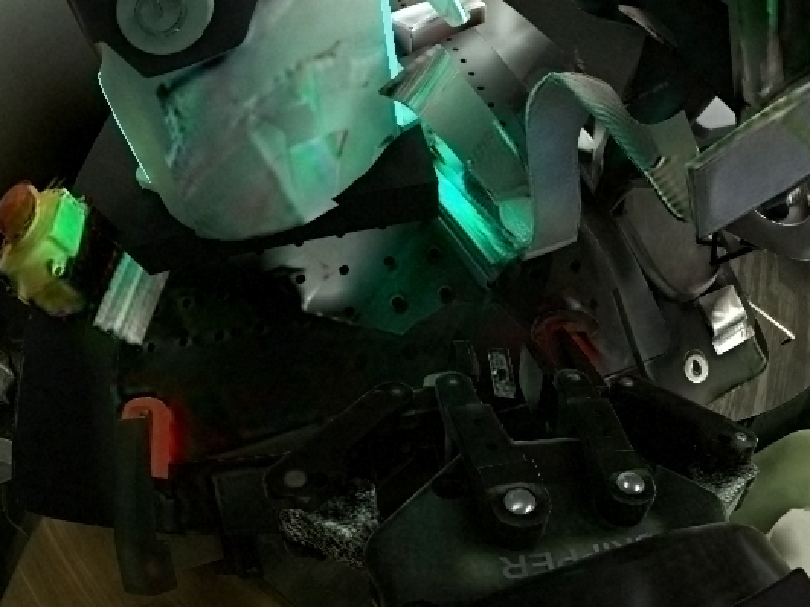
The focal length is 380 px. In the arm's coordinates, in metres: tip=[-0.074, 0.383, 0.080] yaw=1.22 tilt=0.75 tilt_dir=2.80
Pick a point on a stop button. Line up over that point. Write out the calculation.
Stop button: pixel (73, 244)
Spot straight below the gripper: (488, 366)
Offset right in the picture ≈ -0.275 m
Offset up in the picture ≈ 0.058 m
Picture right, in the arm's axes = (cos(yaw), sin(yaw)) = (cos(1.22), sin(1.22)) = (0.344, 0.939)
Picture up, in the arm's axes = (-sin(yaw), cos(yaw)) = (-0.939, 0.344)
Move = offset right × picture right + offset up × picture up = -0.275 × (0.344, 0.939) + 0.058 × (-0.939, 0.344) = (-0.149, -0.238) m
Goal = tip + move = (-0.074, 0.383) + (-0.149, -0.238) = (-0.223, 0.145) m
Distance to move = √((-0.149)² + (-0.238)²) = 0.281 m
Lined up to begin with (within 0.02 m)? 0.281 ≥ 0.02, so no
